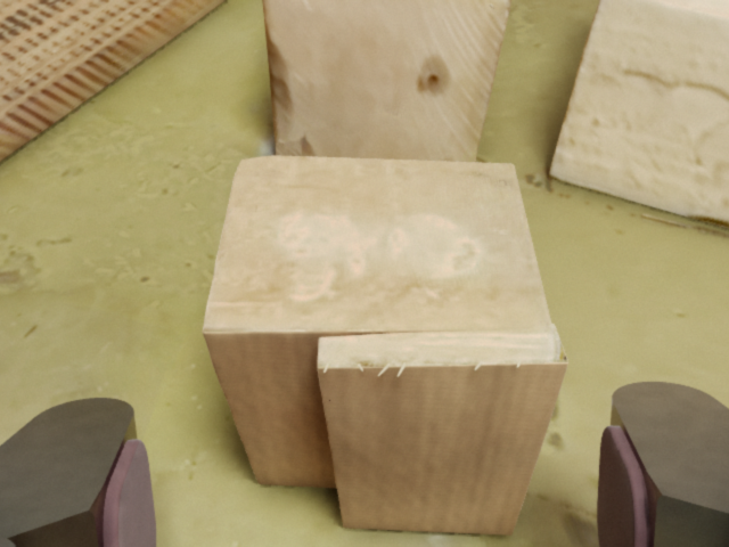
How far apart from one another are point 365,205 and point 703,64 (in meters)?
0.134

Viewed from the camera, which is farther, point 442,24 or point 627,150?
point 627,150

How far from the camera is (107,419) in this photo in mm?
165

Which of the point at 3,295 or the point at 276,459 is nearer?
the point at 276,459

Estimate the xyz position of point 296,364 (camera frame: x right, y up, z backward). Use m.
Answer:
(-0.015, -0.020, -0.181)

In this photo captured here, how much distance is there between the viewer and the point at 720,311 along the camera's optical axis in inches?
10.89

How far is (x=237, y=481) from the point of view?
0.773 feet

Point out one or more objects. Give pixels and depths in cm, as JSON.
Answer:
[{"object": "light wooden block", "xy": [351, 286], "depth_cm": 18.0}]

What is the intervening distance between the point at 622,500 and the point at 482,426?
0.040 meters

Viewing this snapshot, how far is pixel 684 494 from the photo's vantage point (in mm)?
132

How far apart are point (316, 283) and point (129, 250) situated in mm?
134

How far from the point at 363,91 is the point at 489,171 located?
0.318 feet

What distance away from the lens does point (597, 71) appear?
27.8 centimetres

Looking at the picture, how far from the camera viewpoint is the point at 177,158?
32.3 cm

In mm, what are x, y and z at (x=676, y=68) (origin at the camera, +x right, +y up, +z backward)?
(101, 67, -266)

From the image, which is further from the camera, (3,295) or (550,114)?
(550,114)

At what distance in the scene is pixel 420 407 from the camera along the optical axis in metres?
0.174

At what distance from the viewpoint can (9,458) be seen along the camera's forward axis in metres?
0.151
